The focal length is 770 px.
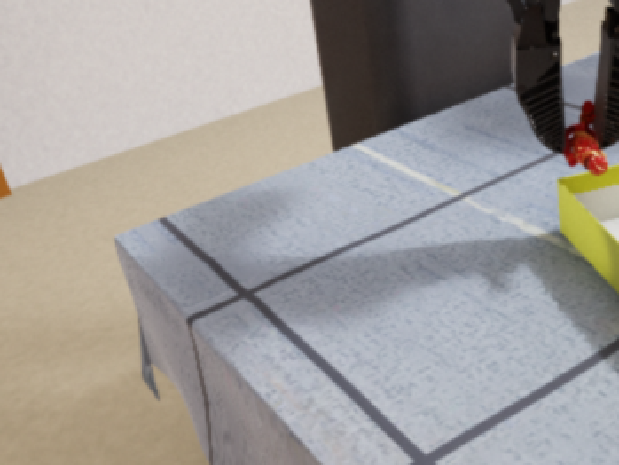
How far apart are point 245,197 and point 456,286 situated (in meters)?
0.193

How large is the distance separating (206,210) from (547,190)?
231 mm

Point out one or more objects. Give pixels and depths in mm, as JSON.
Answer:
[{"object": "red braided bracelet", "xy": [587, 155], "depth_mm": 379}]

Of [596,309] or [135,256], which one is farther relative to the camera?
[135,256]

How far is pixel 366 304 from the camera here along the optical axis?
41.2cm

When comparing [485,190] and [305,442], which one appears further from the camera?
[485,190]

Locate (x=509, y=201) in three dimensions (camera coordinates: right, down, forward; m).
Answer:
(0.129, -0.020, 0.487)

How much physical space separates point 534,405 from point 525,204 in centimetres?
18.5

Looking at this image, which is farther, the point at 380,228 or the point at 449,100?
the point at 449,100

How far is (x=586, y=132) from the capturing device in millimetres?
413

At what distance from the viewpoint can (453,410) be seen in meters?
0.330

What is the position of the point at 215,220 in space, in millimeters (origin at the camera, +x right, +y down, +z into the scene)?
(-63, -7, 526)

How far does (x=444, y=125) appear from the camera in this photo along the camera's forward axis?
2.005 feet

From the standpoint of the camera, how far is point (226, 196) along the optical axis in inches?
21.96

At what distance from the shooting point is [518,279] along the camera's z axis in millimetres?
409

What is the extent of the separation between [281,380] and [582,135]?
0.201 metres

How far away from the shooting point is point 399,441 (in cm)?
32.0

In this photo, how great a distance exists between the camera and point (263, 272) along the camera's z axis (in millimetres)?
460
